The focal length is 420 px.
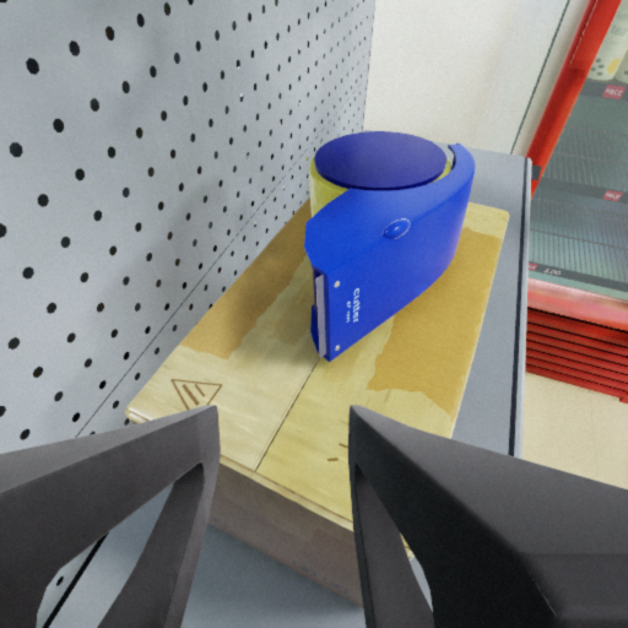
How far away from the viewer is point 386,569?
0.236 feet

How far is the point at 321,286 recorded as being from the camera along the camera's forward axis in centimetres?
18.3

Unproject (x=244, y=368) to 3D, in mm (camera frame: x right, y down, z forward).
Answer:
(-36, 29, 219)

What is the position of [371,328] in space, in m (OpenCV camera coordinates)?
(0.031, 0.008, 0.226)

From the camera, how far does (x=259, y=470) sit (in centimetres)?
18.4

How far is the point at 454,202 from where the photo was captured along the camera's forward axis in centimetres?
22.2

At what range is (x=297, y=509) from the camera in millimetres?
185

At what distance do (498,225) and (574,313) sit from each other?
1237 mm

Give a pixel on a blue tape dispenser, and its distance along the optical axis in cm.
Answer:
(373, 211), 20.9 cm

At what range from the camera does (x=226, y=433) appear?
0.195m

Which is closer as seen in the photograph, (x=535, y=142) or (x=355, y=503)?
(x=355, y=503)

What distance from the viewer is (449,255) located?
25.6cm

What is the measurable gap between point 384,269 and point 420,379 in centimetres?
6.0

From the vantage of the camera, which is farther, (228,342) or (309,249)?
(228,342)

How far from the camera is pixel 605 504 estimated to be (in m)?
0.031

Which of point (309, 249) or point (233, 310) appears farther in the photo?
point (233, 310)

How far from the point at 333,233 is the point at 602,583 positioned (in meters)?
0.183
